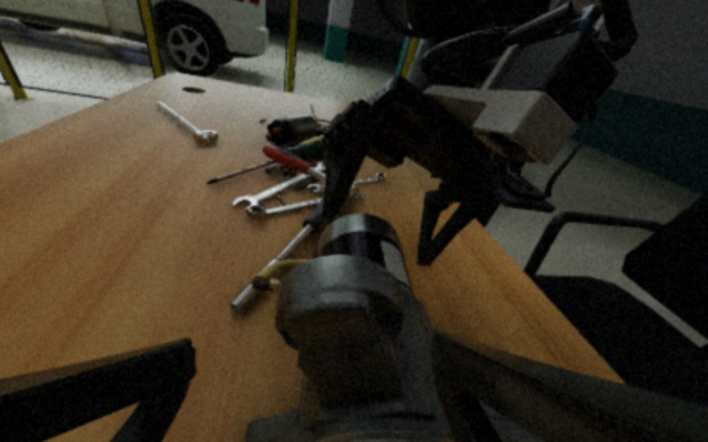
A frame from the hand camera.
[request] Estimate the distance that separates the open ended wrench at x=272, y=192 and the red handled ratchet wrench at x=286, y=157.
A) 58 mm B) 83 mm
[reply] A)
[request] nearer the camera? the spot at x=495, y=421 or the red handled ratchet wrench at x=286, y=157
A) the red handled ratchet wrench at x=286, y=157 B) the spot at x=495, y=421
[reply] B)
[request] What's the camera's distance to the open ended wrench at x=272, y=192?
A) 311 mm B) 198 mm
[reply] A)
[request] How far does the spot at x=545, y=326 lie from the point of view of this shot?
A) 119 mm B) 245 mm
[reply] B)
